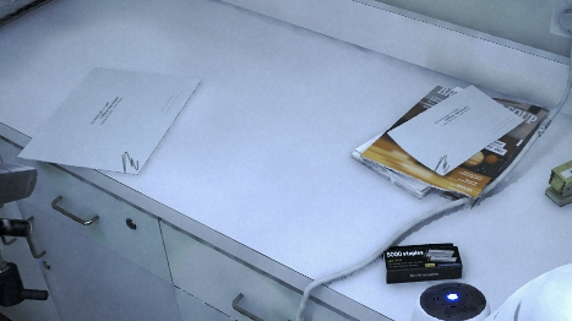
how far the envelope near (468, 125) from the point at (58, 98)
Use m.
I'd say 0.79 meters.
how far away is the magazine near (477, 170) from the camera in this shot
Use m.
Roughly 1.36 meters.
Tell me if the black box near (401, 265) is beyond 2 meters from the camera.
No.
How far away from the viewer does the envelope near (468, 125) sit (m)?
Around 1.45 meters.
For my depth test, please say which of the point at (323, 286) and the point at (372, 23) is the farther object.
The point at (372, 23) is further away.
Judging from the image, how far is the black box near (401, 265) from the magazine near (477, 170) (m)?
approx 0.25 meters
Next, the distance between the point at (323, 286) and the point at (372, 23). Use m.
I get 0.65 meters.
